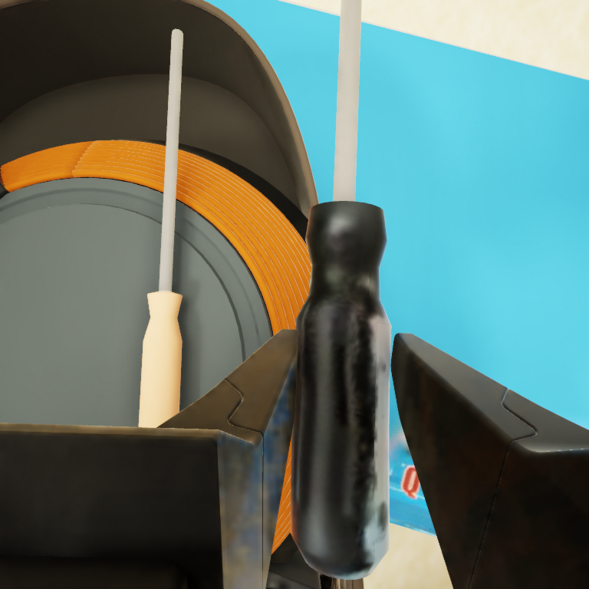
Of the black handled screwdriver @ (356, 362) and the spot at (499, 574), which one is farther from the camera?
black handled screwdriver @ (356, 362)
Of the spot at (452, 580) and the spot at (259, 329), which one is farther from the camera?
spot at (259, 329)
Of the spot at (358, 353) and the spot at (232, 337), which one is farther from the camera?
spot at (232, 337)
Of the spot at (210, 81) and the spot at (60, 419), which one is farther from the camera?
spot at (210, 81)
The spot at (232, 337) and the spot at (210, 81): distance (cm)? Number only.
18.1
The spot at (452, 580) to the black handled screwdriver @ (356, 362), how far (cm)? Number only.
4.6
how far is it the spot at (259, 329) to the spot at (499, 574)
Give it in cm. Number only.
10.9
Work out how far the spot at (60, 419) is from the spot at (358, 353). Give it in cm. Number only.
11.4
